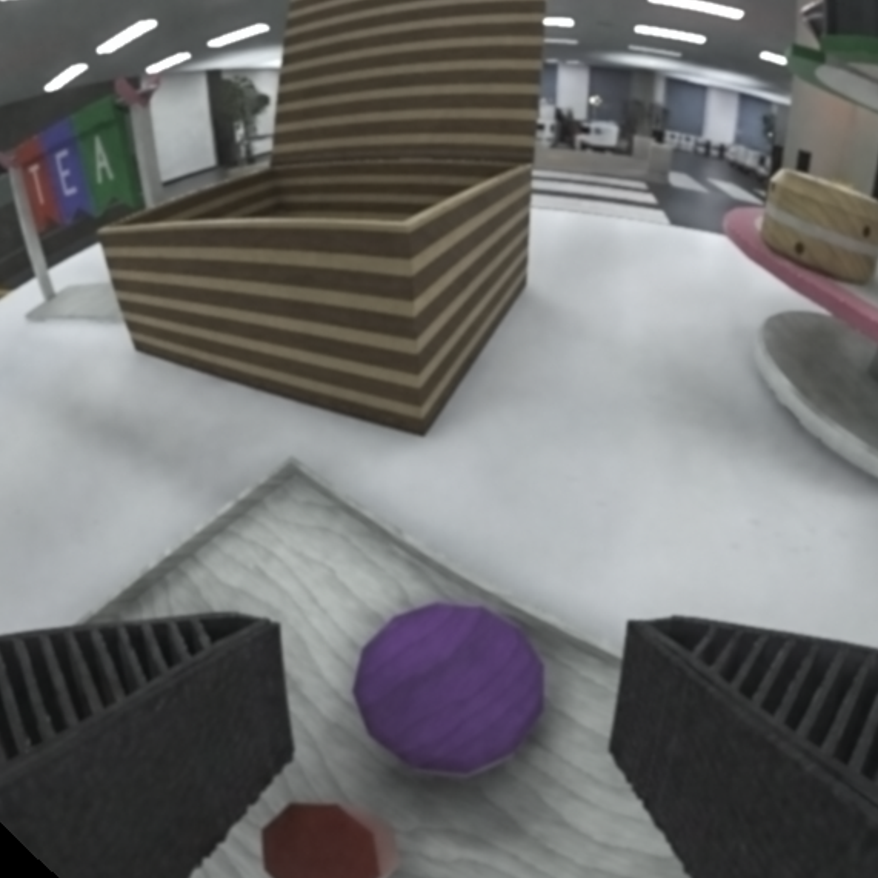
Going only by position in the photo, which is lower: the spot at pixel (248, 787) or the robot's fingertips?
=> The spot at pixel (248, 787).
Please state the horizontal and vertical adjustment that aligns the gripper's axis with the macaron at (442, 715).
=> Left by 0.1 inches, down by 0.4 inches.
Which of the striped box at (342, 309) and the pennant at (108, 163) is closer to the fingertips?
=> The striped box.
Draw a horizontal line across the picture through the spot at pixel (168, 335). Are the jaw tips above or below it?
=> Below.
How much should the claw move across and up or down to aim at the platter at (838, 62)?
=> Right by 6.2 inches, up by 7.3 inches.
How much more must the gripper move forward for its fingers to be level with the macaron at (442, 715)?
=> 0.3 inches.
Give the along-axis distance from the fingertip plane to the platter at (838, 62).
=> 0.9 inches.
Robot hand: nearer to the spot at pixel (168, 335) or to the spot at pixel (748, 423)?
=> The spot at pixel (748, 423).
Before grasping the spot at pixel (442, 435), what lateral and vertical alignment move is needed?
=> Left by 0.3 inches, up by 1.7 inches.
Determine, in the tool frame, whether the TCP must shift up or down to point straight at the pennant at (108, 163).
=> Up.
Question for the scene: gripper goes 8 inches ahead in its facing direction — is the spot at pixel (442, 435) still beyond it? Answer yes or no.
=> No.
